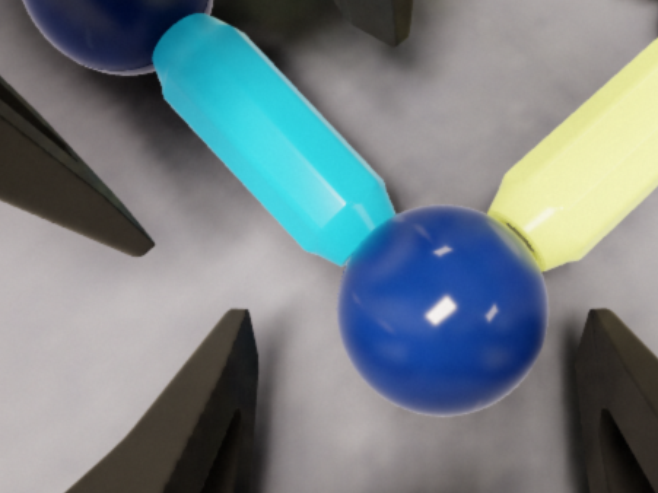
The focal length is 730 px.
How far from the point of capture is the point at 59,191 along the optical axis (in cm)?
8.5

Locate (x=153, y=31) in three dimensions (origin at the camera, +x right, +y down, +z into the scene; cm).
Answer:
(-3.1, -3.8, 13.2)

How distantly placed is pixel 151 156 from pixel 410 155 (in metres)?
0.052

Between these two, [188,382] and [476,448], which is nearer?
[188,382]

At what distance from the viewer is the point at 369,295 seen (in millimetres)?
107

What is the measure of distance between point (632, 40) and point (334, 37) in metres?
0.062

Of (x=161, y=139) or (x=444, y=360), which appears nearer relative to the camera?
(x=444, y=360)

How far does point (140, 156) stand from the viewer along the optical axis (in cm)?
15.0

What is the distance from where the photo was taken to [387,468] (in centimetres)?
12.9

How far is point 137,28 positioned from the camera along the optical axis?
13.1cm

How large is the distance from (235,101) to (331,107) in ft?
0.093

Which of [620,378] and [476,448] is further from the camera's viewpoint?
[476,448]

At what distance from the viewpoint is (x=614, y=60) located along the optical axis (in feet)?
0.484

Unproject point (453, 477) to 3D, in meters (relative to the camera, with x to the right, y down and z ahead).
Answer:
(0.022, 0.041, 0.127)

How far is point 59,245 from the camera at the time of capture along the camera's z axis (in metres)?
0.146

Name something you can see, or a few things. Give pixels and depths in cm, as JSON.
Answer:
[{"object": "blue ball", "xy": [466, 312], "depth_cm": 10.2}, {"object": "light blue stick", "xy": [336, 212], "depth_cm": 12.4}, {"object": "yellow stick", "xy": [558, 216], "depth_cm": 11.2}]

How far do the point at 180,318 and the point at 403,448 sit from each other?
0.158ft

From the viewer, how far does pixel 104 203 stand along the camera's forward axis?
9.2 centimetres
